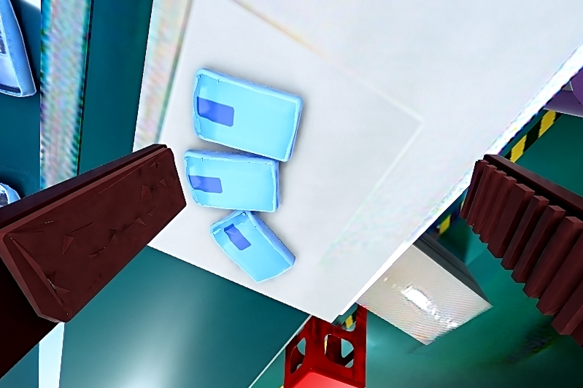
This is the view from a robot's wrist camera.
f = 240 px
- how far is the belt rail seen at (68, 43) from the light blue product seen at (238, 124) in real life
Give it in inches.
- 7.1 inches.
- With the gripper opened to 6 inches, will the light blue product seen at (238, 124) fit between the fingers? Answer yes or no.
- Yes.
